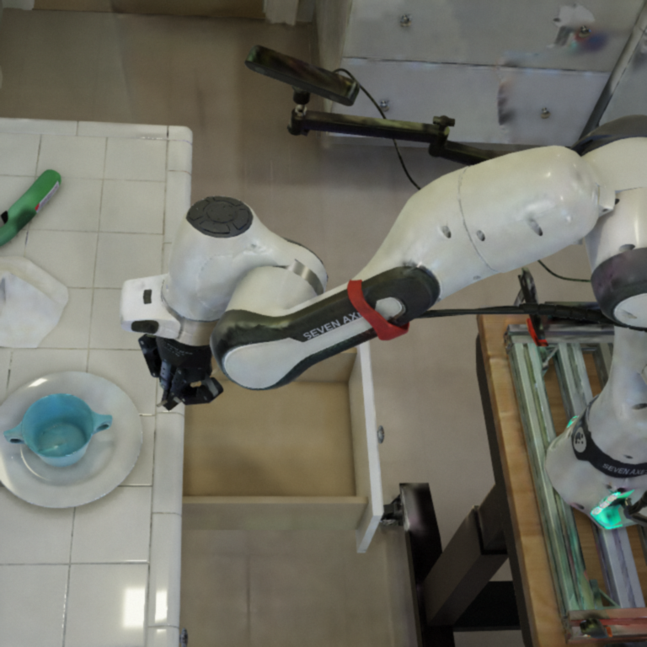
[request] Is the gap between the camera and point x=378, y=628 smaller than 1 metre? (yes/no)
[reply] no
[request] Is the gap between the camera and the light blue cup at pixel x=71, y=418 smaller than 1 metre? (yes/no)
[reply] no
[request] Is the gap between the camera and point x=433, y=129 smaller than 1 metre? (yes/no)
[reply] no
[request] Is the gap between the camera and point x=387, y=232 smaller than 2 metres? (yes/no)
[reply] no
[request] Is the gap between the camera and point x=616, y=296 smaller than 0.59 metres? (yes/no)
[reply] no
